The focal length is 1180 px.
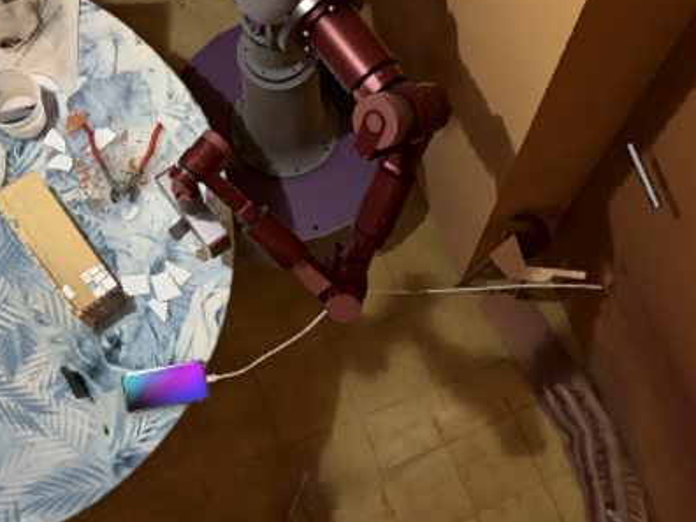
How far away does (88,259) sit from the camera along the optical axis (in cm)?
218.9

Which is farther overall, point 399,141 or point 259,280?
point 259,280

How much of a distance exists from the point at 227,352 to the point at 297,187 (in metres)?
0.491

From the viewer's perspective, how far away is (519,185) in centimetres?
232.1

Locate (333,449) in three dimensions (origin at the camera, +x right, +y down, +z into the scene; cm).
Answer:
(-3.8, 47.0, 293.6)

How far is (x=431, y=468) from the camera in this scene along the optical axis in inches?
115.17

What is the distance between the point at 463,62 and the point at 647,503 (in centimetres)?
130.2

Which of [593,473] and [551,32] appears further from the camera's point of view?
[593,473]

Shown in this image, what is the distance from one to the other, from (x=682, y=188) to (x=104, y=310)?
3.526 ft

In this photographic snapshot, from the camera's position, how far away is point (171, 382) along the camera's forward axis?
2.229 metres

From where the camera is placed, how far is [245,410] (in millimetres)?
2958

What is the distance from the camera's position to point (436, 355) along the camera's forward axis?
9.831 feet

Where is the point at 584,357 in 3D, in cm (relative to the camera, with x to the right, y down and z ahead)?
(60.9, 24.8, 299.9)

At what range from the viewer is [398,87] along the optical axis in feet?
6.198

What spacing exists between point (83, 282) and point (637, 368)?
121.9cm

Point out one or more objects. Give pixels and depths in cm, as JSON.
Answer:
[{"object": "striped floor rug", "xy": [521, 320], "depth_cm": 300.1}, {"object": "wooden box", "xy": [29, 215], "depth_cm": 220.9}]

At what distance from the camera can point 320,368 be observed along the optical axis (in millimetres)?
2986

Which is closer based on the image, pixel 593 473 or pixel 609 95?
pixel 609 95
